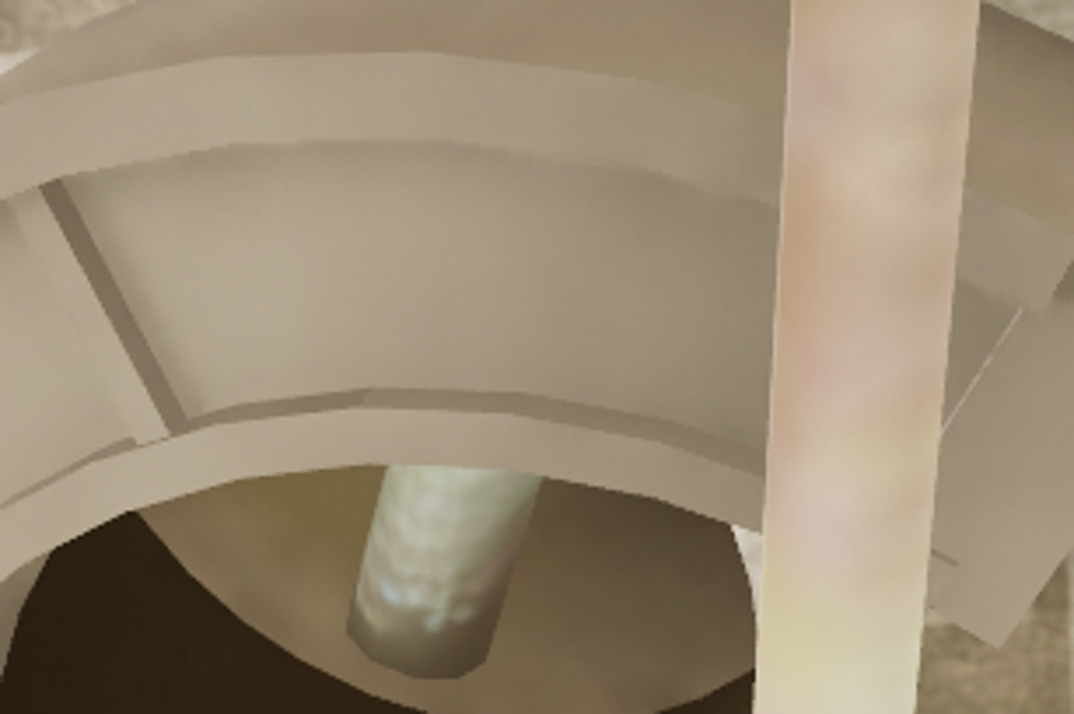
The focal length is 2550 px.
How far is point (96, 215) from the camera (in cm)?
12.5
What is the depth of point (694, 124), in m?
0.11
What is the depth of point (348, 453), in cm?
12.5
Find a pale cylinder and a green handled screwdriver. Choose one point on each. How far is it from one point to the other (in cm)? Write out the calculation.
Pale cylinder: at (425, 624), depth ~ 20.0 cm
Green handled screwdriver: at (834, 565), depth ~ 5.8 cm
Difference in the image plane ~ 3.2 cm
Depth difference = 20.0 - 5.8 = 14.2 cm
Straight-line distance = sqrt(difference in the image plane**2 + depth difference**2) = sqrt(3.2**2 + 14.2**2) = 14.6 cm
